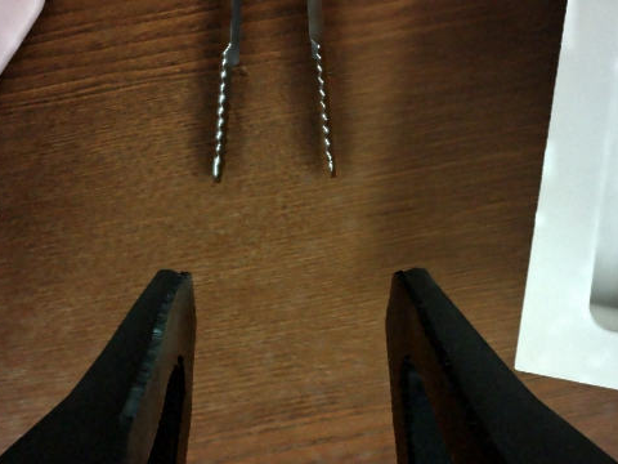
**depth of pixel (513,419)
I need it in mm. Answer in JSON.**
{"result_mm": 67}

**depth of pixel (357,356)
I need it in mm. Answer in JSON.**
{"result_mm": 233}

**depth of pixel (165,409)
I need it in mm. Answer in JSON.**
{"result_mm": 94}

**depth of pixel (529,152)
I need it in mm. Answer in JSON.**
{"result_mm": 237}

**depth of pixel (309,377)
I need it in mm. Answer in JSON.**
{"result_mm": 233}

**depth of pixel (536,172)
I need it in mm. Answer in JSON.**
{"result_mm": 236}

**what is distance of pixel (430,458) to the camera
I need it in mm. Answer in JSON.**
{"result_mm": 93}

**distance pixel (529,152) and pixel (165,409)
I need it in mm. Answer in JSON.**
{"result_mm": 185}

